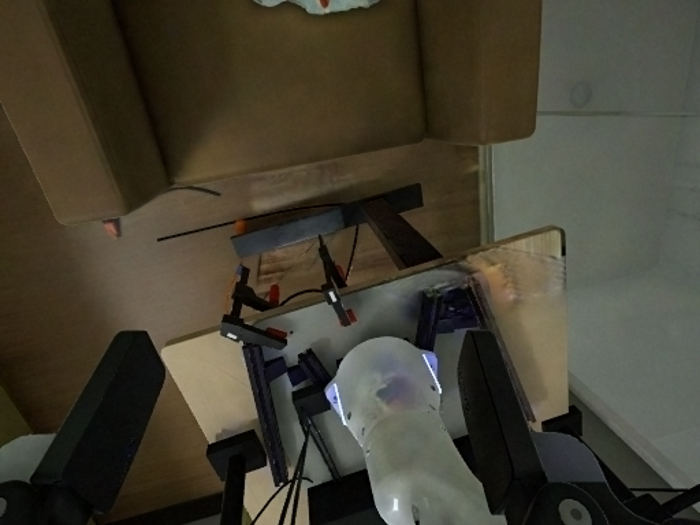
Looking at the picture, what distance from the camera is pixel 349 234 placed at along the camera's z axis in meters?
1.373

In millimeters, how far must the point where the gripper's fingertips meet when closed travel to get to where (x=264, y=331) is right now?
497

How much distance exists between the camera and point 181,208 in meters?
1.240

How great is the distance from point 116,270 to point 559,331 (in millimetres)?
1306

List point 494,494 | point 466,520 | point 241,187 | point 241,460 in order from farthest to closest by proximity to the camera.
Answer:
point 241,187, point 241,460, point 466,520, point 494,494

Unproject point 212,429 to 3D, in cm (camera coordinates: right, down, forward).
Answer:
(-24.2, 29.5, 67.0)

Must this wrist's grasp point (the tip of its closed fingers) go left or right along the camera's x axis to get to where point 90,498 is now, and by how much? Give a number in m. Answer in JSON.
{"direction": "left", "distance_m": 0.042}

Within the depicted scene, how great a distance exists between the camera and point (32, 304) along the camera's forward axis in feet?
4.160

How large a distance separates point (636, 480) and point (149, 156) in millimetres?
1269

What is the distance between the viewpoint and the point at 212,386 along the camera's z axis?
637 millimetres

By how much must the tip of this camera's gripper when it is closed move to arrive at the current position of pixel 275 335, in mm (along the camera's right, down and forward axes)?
(-105, 98, 479)

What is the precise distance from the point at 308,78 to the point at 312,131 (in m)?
0.099

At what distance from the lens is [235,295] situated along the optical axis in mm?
660

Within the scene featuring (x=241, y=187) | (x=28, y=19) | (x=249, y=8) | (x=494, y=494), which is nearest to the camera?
(x=494, y=494)

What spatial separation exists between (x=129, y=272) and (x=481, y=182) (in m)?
1.274

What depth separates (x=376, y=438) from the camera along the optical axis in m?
0.453

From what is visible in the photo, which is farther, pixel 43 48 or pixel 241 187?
pixel 241 187

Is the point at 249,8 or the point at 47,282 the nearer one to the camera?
the point at 249,8

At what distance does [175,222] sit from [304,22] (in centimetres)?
79.2

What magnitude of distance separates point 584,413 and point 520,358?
1.828 ft

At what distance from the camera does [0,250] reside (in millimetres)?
1192

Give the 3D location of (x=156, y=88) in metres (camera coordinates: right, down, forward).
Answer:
(-0.368, -0.331, 0.723)

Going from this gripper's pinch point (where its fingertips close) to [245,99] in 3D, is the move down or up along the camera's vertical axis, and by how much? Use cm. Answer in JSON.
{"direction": "up", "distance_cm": 33.5}

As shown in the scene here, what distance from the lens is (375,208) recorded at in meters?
1.147

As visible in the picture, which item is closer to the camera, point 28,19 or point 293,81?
point 28,19

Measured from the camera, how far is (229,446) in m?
0.651

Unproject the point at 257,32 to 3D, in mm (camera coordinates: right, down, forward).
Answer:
(-172, -429, 709)
